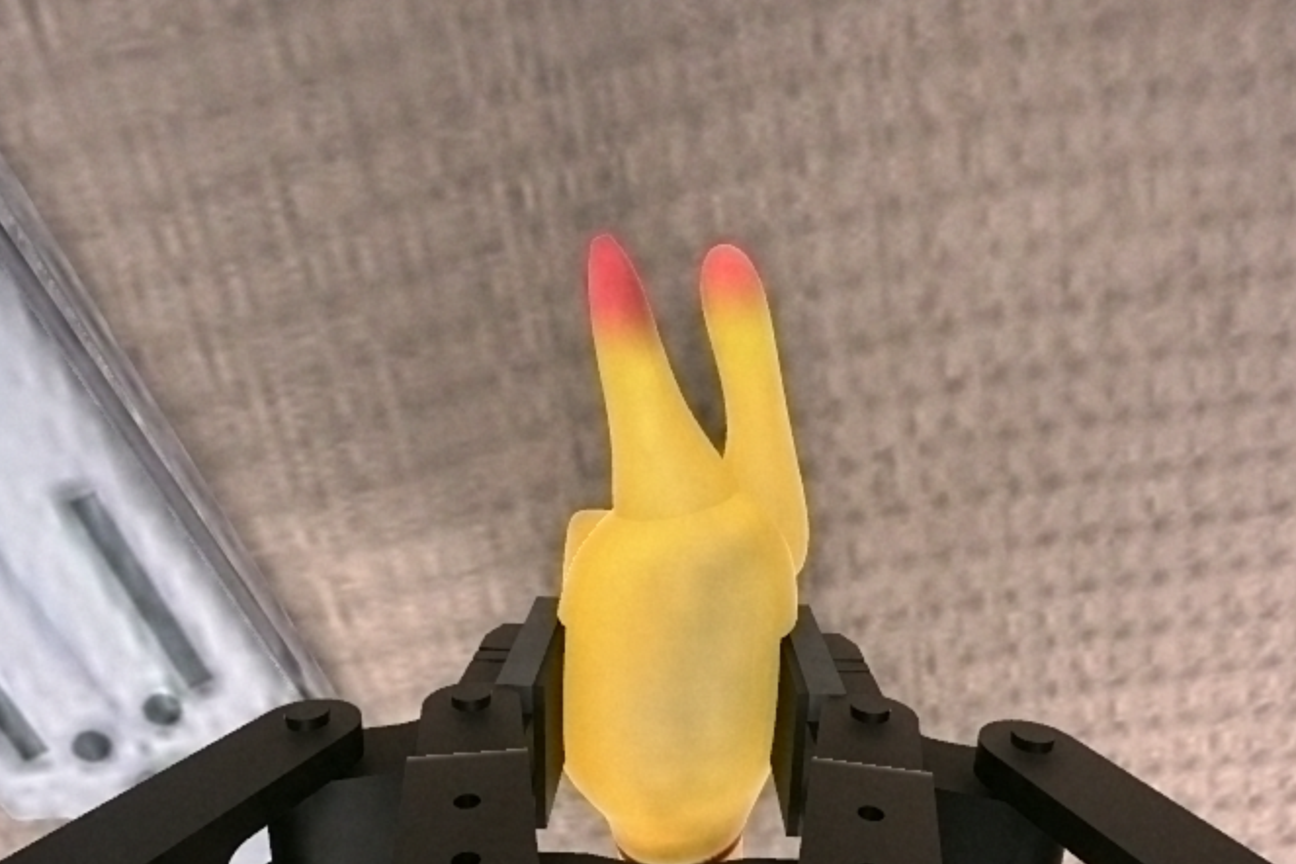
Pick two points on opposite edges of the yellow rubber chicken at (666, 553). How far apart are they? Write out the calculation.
Physical span ≈ 3.9 cm
Opposite edges: (564, 544), (803, 565)
Span in pixels = √((803 − 564)² + (565 − 544)²) = 240 px
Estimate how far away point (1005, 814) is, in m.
0.107
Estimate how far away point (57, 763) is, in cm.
17.7
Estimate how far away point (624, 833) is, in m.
0.156
